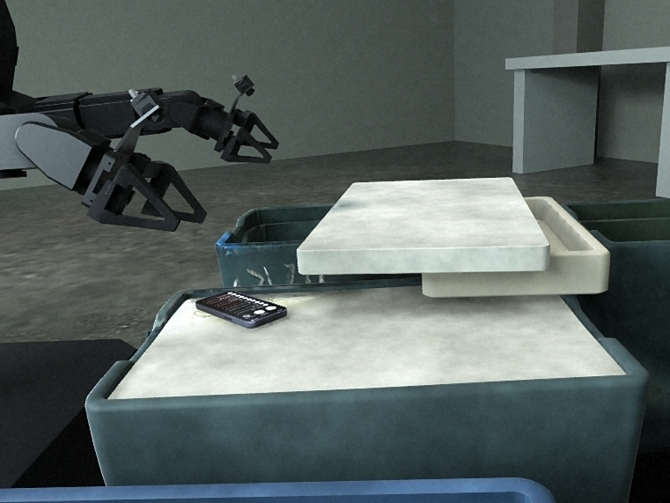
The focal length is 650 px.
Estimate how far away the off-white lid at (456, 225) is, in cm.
98.2
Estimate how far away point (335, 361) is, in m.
0.785
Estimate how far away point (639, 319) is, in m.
1.231
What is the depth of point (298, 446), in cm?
69.5
